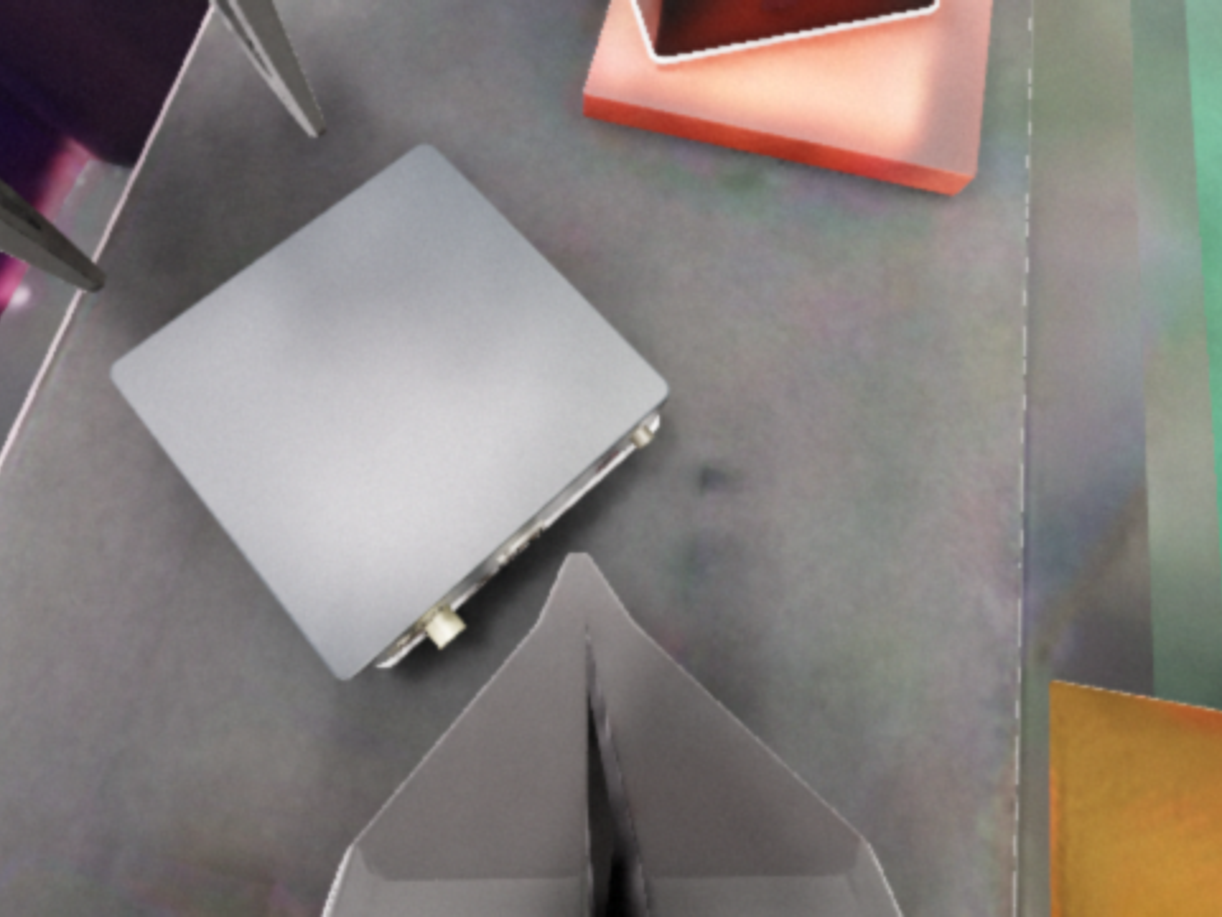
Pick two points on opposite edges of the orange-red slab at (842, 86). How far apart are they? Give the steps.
True size ≈ 13.3 cm
Opposite edges: (593, 63), (982, 99)
Size in the image = √((982 - 593)² + (99 - 63)²) = 391 px
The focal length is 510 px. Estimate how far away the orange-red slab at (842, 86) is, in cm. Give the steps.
Distance = focal length × true size / size in the image = 510 × 13.3 / 391 = 17.3 cm
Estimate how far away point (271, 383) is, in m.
0.131
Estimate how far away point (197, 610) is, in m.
0.147
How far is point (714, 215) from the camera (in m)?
0.176
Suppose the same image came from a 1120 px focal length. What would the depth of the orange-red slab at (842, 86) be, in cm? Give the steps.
Distance = focal length × true size / size in the image = 1120 × 13.3 / 391 = 38.1 cm
